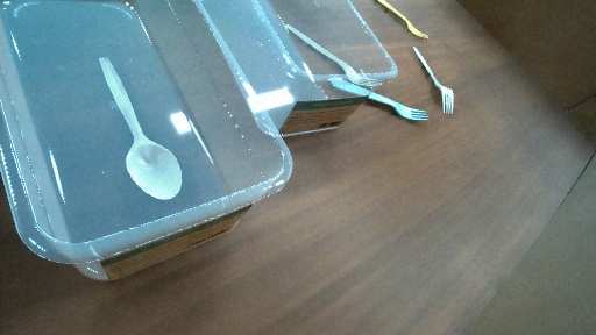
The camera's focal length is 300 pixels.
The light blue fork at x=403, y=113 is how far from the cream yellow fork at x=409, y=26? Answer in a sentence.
They're about 280 mm apart.
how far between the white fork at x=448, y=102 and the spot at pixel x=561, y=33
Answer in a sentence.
It comes to 474 mm.
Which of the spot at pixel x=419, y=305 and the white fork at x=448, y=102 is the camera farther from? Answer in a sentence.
The white fork at x=448, y=102 lies farther out.
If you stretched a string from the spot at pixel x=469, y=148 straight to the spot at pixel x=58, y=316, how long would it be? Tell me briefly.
About 517 mm.
